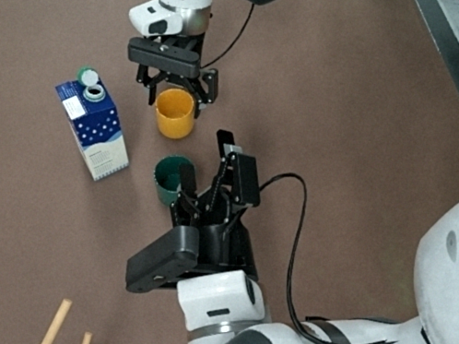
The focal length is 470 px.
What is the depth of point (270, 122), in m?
0.956
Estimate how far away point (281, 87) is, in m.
1.009
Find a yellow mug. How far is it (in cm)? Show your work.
Position in the image: (170, 121)
Opposite edges: (174, 88), (174, 138)
Size in the image = 138 − 88 = 50 px
True size ≈ 9.6 cm
Depth = focal length × true size ÷ size in the image = 470 × 9.6 ÷ 50 = 90.2 cm
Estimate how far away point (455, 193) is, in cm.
86.7
